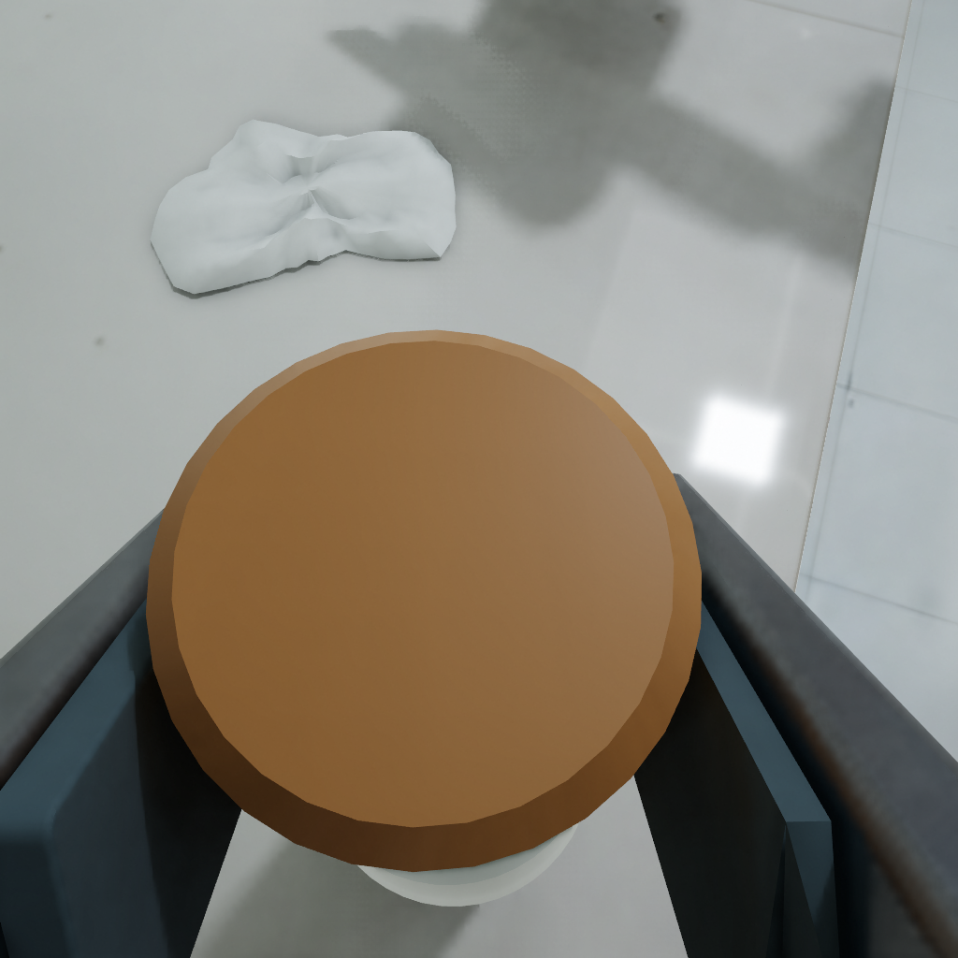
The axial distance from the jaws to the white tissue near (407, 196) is 13.0 in.
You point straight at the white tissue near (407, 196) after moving 0.8 in left and 1.3 in up.
